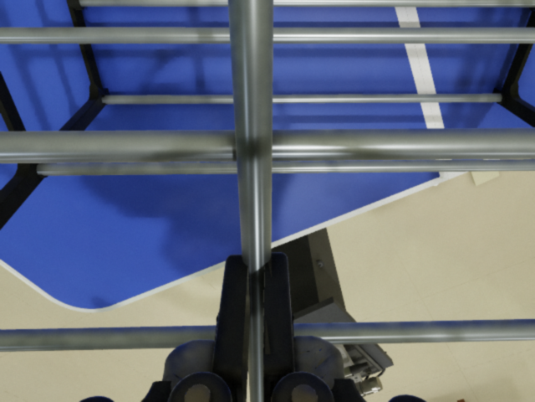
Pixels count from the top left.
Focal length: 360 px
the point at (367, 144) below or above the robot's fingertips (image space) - Above
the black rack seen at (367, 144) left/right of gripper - Right
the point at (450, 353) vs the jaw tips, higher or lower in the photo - Lower
